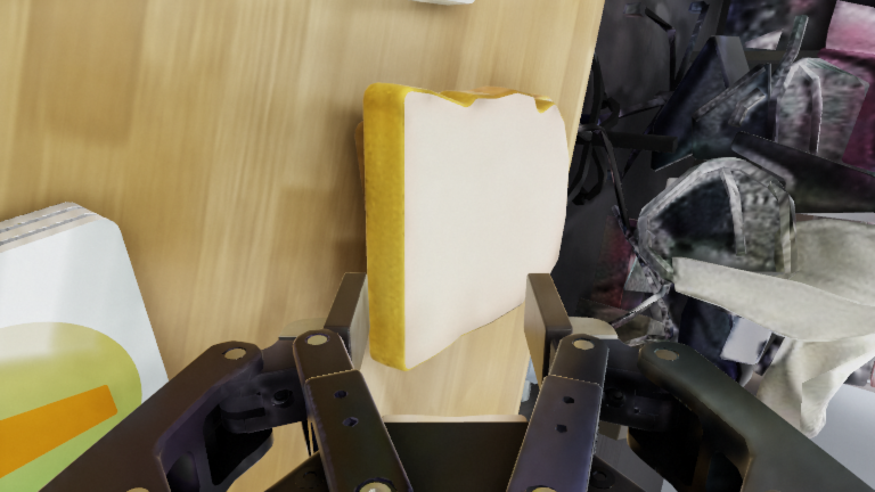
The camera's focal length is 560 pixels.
[request] How far are the pincers' tips from pixel (204, 121)? Tell me briefly.
[reply] 0.096 m.
[request] How far are the pincers' tips from pixel (426, 139)? Tell me briefly.
[reply] 0.058 m.
[request] How far are the pincers' tips from pixel (322, 26)? Tell me briefly.
[reply] 0.109 m.
